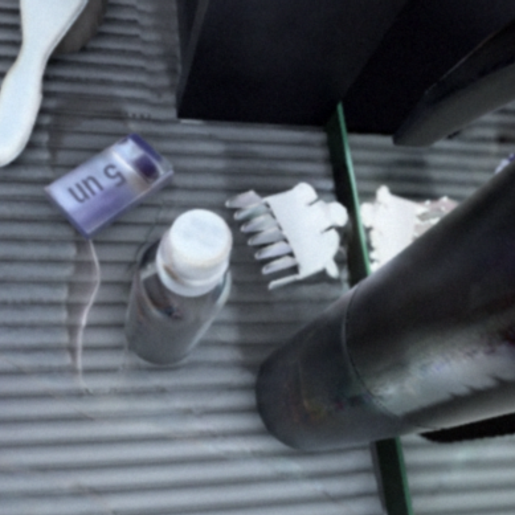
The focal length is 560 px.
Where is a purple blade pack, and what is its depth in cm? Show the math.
Position in the image: (99, 195)
Opposite edges: (63, 216), (156, 150)
Span in the image = √((156 - 63)² + (216 - 150)²) = 114 px
Real span ≈ 5.8 cm
Depth = focal length · real span / span in the image = 560 · 5.8 / 114 = 28.5 cm
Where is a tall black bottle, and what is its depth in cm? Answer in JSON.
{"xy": [307, 372], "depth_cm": 19.7}
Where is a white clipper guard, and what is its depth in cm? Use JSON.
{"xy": [309, 228], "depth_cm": 28.4}
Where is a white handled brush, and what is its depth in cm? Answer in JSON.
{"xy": [11, 109], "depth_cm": 27.0}
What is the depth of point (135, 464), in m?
0.242
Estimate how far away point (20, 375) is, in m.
0.245
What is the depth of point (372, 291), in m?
0.157
